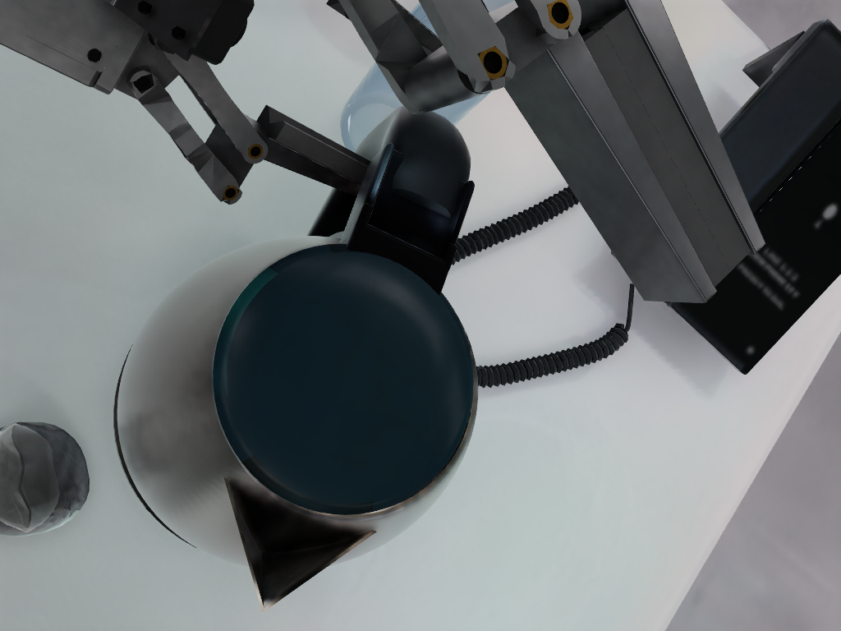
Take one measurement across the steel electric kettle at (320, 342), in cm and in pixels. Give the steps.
Physical size ≈ 12.5 cm
Endpoints: (243, 246), (442, 493)
Apparent size = √((442 - 243)² + (493 - 246)²) = 317 px
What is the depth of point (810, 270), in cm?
60.7
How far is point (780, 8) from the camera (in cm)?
170.7
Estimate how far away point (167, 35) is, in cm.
28.8
